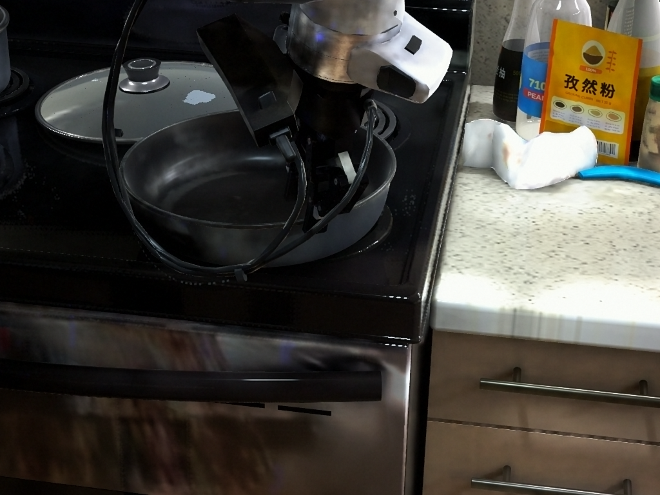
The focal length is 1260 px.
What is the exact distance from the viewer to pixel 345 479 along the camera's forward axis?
1242 millimetres

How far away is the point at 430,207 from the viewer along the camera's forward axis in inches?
50.98

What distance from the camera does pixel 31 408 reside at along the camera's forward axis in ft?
4.16

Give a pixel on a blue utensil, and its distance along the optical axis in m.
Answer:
(591,173), 1.504 m

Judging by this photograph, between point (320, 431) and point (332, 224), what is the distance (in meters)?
0.21

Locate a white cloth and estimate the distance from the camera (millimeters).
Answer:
(578, 150), 1498 millimeters

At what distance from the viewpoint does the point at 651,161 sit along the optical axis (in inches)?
59.25

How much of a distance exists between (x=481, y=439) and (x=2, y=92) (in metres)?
0.71

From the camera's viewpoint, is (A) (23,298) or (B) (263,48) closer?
(B) (263,48)

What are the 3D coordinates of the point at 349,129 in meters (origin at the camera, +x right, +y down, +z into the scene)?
(0.016, -0.096, 1.034)

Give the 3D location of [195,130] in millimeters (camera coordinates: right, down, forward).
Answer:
(-142, -124, 1341)

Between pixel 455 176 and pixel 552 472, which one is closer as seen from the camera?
pixel 552 472

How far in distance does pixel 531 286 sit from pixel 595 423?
0.558 feet

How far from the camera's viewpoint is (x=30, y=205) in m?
1.31

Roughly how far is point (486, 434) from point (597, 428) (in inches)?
4.60

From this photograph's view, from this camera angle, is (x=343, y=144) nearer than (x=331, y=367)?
Yes

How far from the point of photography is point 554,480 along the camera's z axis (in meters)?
1.37

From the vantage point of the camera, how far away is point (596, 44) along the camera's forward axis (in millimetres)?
1484

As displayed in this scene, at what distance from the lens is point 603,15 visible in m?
1.70
